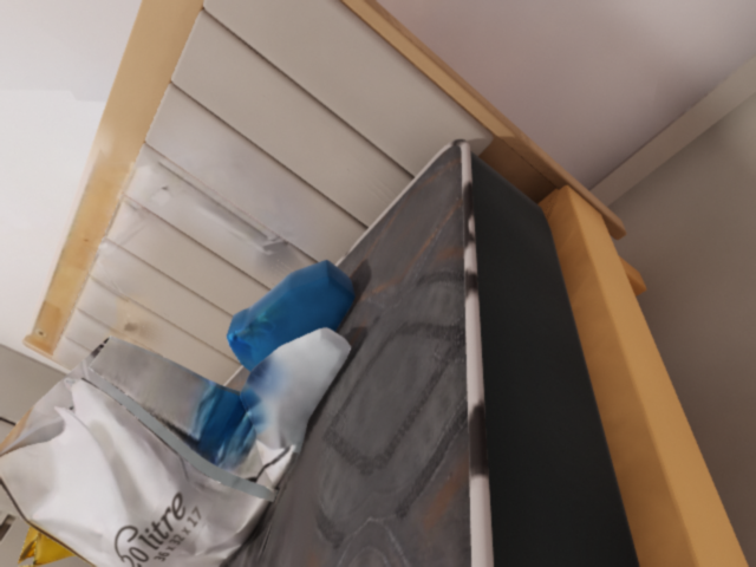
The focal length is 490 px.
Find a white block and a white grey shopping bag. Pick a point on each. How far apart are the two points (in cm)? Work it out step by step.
White block: at (291, 372), depth ~ 72.6 cm
White grey shopping bag: at (156, 438), depth ~ 65.8 cm
Difference across the image ~ 18.6 cm
Depth difference = 72.6 - 65.8 = 6.8 cm
Total distance = sqrt(difference across the image**2 + depth difference**2) = sqrt(18.6**2 + 6.8**2) = 19.8 cm
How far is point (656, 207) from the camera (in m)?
1.136
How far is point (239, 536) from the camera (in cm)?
67.2
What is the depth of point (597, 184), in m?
1.252
